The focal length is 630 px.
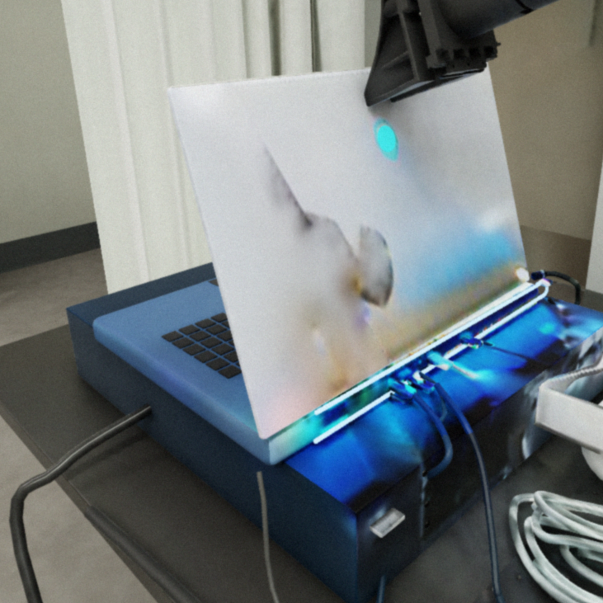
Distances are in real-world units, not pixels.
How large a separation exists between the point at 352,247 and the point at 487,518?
9.12 inches

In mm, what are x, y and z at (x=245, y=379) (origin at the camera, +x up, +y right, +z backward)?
(-54, -39, -450)

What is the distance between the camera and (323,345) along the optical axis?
19.54 inches

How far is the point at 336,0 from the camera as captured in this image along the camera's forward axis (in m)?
1.724

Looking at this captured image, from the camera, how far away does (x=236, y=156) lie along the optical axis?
0.442m

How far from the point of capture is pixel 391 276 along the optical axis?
0.549 m

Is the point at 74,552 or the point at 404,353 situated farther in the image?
the point at 74,552

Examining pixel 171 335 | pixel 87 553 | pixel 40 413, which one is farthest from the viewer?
pixel 87 553

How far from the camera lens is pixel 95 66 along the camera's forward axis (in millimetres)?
1636

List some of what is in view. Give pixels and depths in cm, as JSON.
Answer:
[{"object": "laptop", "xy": [392, 241], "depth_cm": 55.0}]

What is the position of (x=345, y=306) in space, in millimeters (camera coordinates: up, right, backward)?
(-4, 36, -512)

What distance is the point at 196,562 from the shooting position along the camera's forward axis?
523mm

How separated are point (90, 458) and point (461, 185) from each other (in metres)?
0.465

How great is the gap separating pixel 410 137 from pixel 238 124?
0.194 m

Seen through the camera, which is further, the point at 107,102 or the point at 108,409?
the point at 107,102

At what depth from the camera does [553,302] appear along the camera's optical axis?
2.351ft

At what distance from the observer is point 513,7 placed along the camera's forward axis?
40.8cm

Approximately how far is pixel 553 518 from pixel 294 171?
33.4 centimetres
